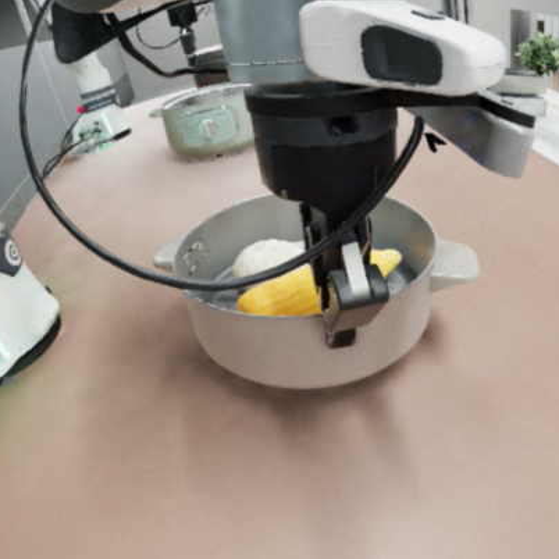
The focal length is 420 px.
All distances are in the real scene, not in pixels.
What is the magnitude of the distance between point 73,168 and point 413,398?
1197mm

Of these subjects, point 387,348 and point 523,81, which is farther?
point 523,81

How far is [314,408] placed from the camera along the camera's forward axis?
0.363 m

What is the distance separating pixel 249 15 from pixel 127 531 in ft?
1.165

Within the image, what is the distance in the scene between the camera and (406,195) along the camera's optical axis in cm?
66.9

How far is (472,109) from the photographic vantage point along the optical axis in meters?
0.184

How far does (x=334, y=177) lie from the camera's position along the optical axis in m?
0.197

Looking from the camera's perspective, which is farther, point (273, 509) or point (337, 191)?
point (273, 509)

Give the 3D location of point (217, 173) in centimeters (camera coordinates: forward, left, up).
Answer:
(86.0, 12.4, 22.3)

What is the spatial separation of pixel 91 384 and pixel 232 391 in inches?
6.64

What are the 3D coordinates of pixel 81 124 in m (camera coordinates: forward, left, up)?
(1.268, 0.640, 0.551)

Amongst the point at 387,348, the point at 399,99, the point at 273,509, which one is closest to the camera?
the point at 399,99

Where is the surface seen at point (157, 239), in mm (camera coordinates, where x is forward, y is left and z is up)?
(666, 193, 68)

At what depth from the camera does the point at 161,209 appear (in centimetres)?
76.2

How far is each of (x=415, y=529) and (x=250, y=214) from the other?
1.213 feet

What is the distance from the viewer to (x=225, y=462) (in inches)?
12.96

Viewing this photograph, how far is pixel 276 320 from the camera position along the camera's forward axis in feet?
0.979

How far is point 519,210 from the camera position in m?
0.605

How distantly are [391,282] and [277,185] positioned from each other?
269 mm

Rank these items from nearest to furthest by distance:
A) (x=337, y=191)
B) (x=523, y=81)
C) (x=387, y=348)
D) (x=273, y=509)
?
1. (x=337, y=191)
2. (x=273, y=509)
3. (x=387, y=348)
4. (x=523, y=81)

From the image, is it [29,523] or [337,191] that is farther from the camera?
[29,523]

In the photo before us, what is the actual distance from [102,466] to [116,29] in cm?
35.4

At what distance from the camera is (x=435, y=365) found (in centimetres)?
38.3
